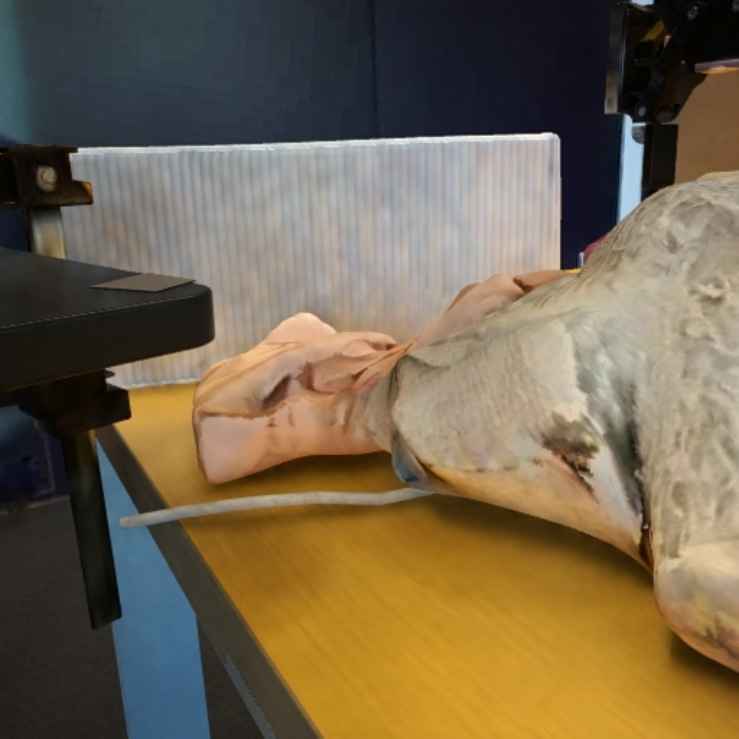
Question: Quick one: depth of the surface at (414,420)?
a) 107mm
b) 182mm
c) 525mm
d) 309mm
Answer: d)

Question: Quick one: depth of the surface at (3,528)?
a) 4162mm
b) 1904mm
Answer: b)

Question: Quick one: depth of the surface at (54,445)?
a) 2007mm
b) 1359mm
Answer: a)

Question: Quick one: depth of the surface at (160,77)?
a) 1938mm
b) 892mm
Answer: a)

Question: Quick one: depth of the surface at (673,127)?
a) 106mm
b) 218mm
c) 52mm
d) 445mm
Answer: d)

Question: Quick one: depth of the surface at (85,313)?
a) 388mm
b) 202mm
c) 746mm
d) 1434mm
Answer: b)

